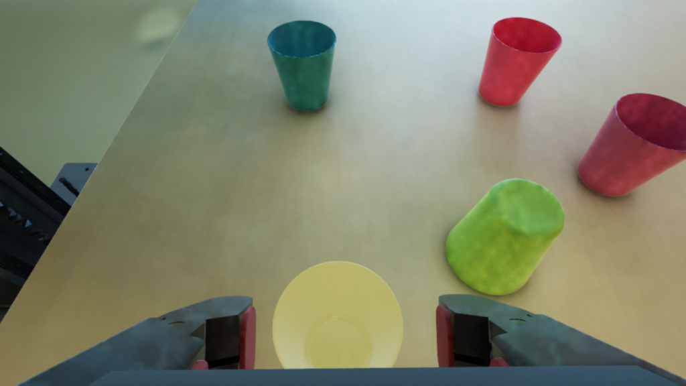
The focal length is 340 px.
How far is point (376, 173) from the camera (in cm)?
36.9
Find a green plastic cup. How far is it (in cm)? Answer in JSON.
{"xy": [502, 241], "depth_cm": 24.4}
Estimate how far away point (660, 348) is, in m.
0.268
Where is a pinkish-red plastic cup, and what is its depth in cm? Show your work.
Position in the image: (507, 68)
Endpoints: (489, 41), (536, 77)
Apparent size = sqrt((536 - 489)**2 + (77 - 41)**2) = 59 px
Real size ~ 6.9 cm
Distance from the camera = focal length * real size / apparent size = 340 * 6.9 / 59 = 39.8 cm
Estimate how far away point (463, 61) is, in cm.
49.2
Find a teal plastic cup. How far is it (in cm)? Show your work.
Position in the image: (306, 79)
Endpoints: (278, 73), (334, 55)
Apparent size = sqrt((334 - 278)**2 + (73 - 55)**2) = 59 px
Real size ~ 6.7 cm
Distance from the camera = focal length * real size / apparent size = 340 * 6.7 / 59 = 38.6 cm
